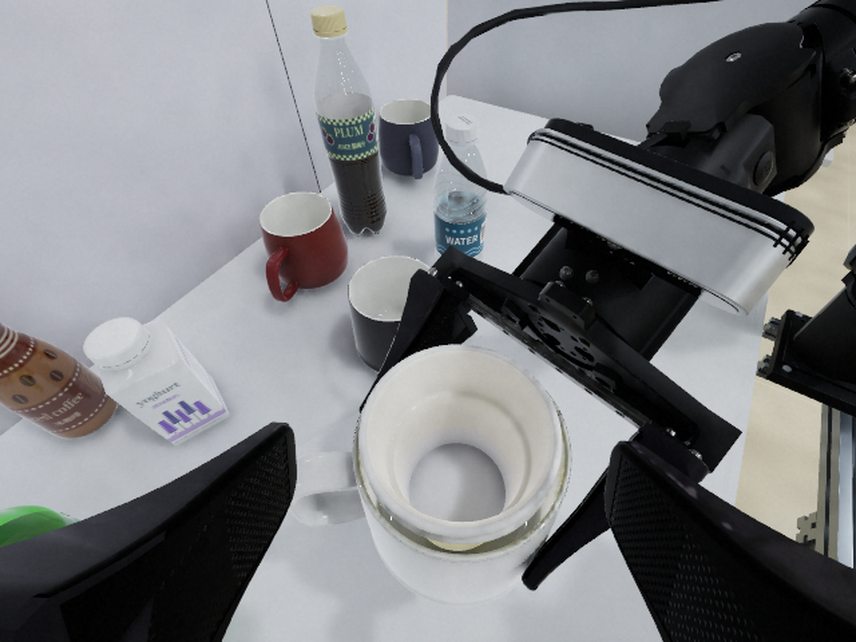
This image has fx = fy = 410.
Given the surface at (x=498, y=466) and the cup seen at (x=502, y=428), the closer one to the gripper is the cup seen at (x=502, y=428).
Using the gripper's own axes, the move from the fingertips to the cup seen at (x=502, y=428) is 2.4 centimetres right, 3.1 centimetres down and 6.9 centimetres forward.
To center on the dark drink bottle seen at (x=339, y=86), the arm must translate left.
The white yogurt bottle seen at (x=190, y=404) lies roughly 32.2 centimetres from the fingertips.
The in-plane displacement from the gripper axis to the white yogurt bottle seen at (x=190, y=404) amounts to 22.3 centimetres left and 9.9 centimetres down.
